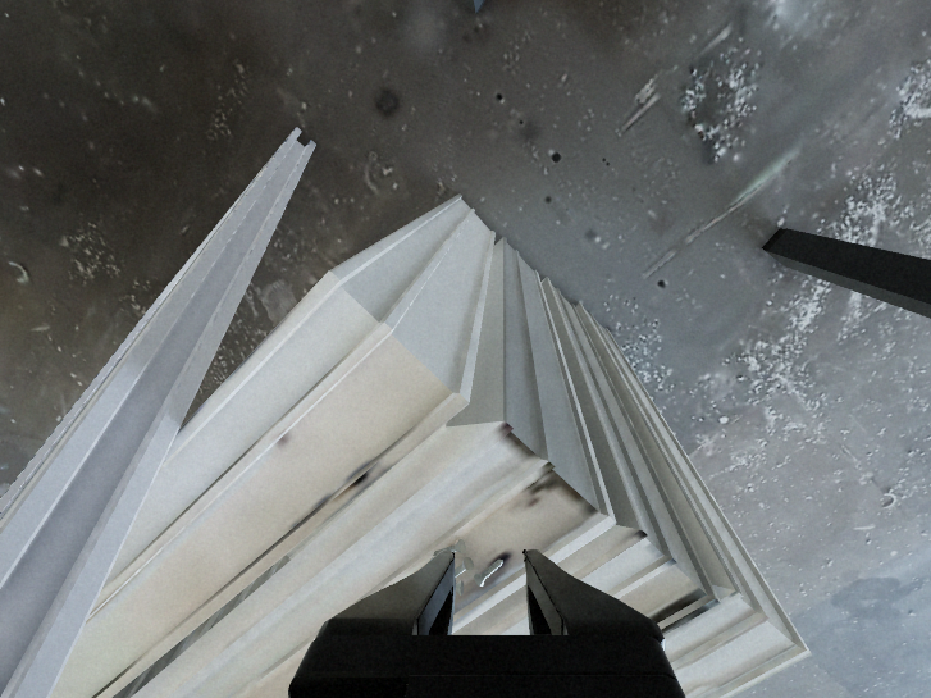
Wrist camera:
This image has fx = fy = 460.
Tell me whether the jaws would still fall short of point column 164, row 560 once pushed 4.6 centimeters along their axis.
yes
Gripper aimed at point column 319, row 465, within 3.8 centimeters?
no
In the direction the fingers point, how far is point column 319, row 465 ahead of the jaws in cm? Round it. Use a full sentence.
In the gripper's forward direction, the gap from the tips to point column 319, row 465 measures 8 centimeters.
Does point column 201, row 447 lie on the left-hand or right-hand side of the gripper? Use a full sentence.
To line up with point column 201, row 447, the gripper must shift left.
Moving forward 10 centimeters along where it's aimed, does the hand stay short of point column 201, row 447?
no
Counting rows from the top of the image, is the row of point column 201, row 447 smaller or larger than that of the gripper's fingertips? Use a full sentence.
The row number is smaller for point column 201, row 447.
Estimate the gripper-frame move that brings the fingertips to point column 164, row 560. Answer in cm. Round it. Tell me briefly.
Go 19 centimeters left, 6 centimeters down and 10 centimeters forward.
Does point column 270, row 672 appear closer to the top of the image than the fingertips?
No.
